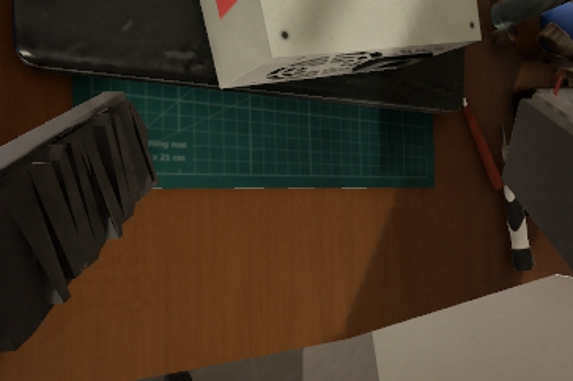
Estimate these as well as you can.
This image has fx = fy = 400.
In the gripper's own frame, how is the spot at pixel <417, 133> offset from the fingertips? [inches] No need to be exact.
right 3 inches, down 4 inches, forward 11 inches
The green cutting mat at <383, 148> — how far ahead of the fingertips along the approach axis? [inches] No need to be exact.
10 inches
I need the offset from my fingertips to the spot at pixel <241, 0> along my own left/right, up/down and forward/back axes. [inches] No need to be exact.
left 2 inches, up 1 inch and forward 6 inches
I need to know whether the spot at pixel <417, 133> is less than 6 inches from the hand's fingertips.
nope
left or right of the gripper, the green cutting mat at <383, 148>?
right
